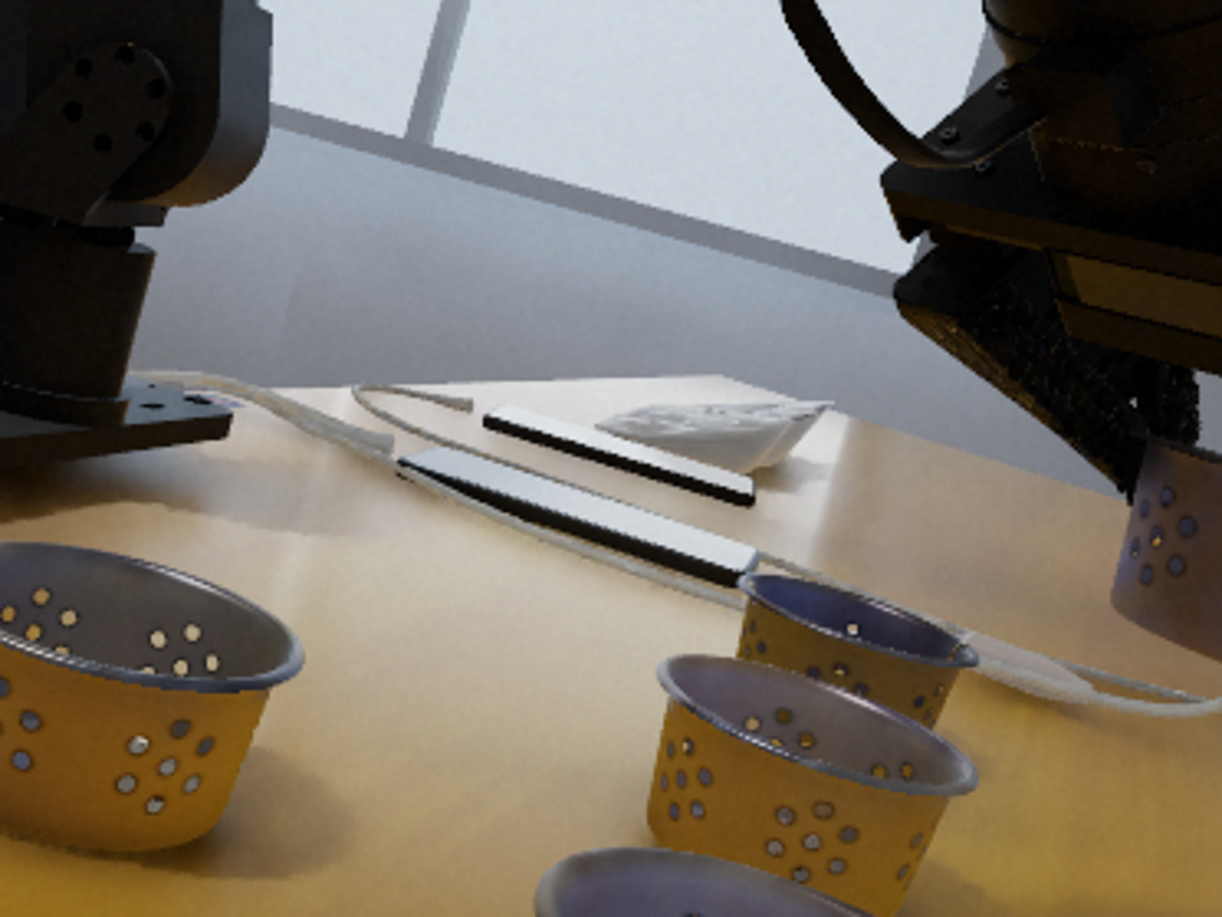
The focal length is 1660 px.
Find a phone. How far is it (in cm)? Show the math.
Position in the image: (586, 442)
Edges: (486, 413), (754, 495)
Span in the image = √((754 - 486)² + (495 - 413)²) = 280 px
Real span ≈ 15.5 cm
Depth = focal length · real span / span in the image = 1660 · 15.5 / 280 = 91.9 cm
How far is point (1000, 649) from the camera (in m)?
0.644
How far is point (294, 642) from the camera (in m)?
0.327
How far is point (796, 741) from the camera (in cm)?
41.2
